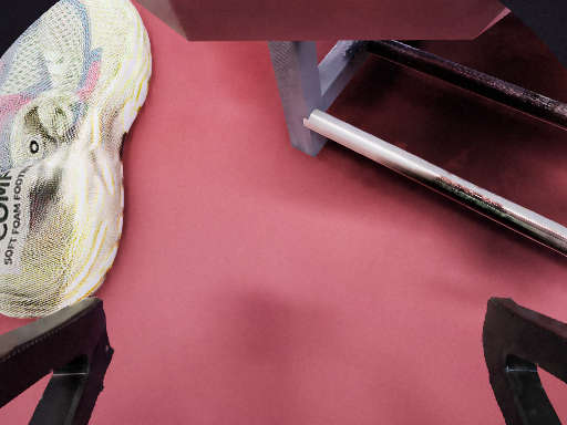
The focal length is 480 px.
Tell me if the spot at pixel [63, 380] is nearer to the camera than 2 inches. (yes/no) no
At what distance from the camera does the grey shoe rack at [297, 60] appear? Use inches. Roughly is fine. 8 inches
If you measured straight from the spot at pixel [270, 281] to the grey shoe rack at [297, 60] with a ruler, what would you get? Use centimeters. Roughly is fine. 11 centimeters
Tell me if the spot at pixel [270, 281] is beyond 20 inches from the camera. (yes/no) no
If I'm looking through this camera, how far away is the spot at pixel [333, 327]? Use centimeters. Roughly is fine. 24 centimeters
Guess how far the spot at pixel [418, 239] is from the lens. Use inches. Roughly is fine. 10 inches
